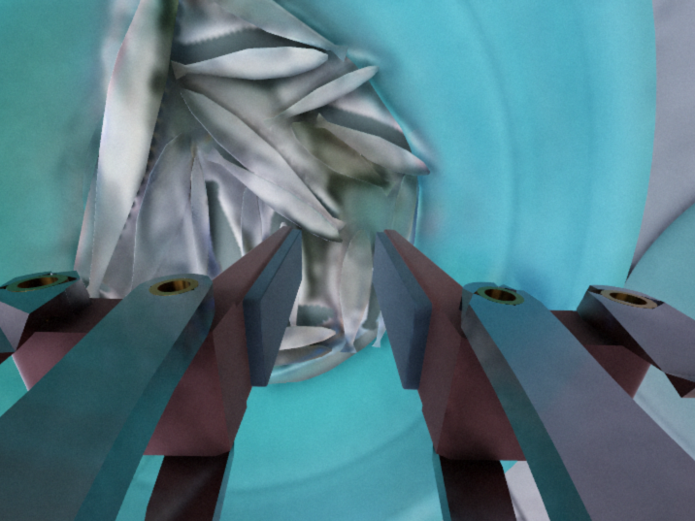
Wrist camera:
The small silver fish at x=121, y=150: lateral and vertical shift needed to align the TCP (m)?
Answer:
left by 0.102 meters; up by 0.038 meters
The spot at x=463, y=183: lateral and vertical shift needed to align the TCP (m)?
Answer:
right by 0.059 meters; up by 0.024 meters
The spot at x=343, y=109: lateral and vertical shift needed to align the TCP (m)?
Answer:
right by 0.003 meters; up by 0.059 meters
The spot at x=295, y=415: lateral and vertical shift needed to align the TCP (m)?
Answer:
left by 0.029 meters; down by 0.123 meters
What's the remaining forward stroke to the small silver fish at x=121, y=150 (m)?
Answer:
0.047 meters
I need the approach-axis distance from the fingertips to the spot at x=295, y=415. [m]
Answer:
0.042 meters
